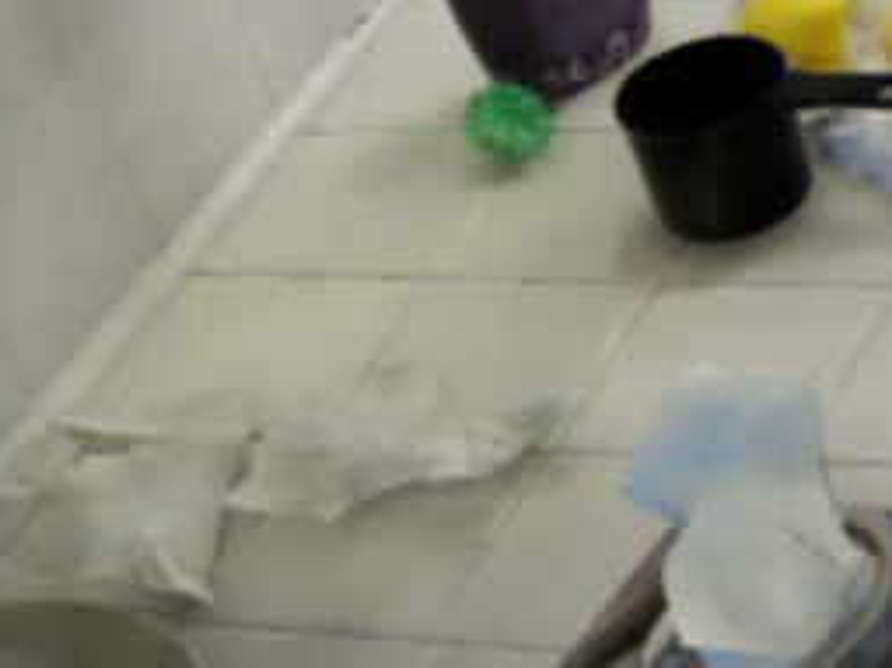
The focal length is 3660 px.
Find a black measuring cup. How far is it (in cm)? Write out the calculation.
Pixel: (683, 148)
Edges: (640, 171), (881, 73)
Span in pixels = sqrt((881 - 640)^2 + (171 - 73)^2) = 260 px
Physical span ≈ 11.1 cm
Depth = focal length * physical span / span in pixels = 3660 * 11.1 / 260 = 156.3 cm
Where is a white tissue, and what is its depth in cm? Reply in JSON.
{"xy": [753, 435], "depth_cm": 112.5}
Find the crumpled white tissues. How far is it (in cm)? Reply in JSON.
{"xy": [393, 424], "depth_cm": 149.4}
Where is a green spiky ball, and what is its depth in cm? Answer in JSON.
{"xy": [501, 110], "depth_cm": 164.5}
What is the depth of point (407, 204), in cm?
165.4
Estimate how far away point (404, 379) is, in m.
1.526
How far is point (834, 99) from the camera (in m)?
1.514
